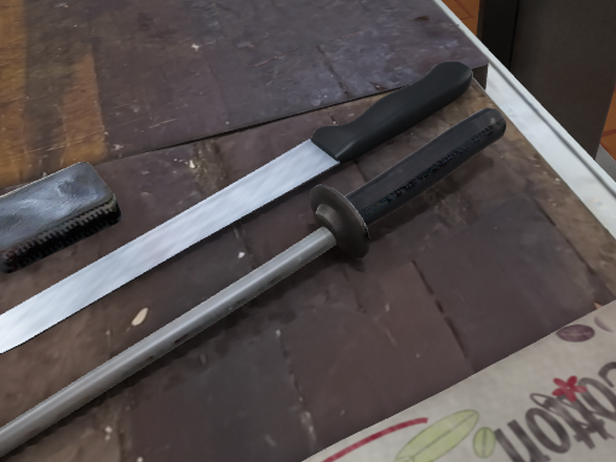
How far into the scene is the honing steel at (364,202), counting from the camera, in cm?
=> 37.1
i need the depth for the silver bladed knife at (294,162)
Use cm.
=> 44.1
If you stretched a string from the silver bladed knife at (294,162) straight to the grey rounded block at (88,209), how long would it be, in cm?
=> 13.0
depth of the grey rounded block at (88,209)
Use cm.
=> 40.9
Determine whether the point at (609,365) is located at a distance greater than 16 centimetres from the camera.
=> yes
distance from camera to the point at (299,76), in cm?
=> 52.5
Estimate the camera's range to the point at (397,226). Use cm.
=> 40.4
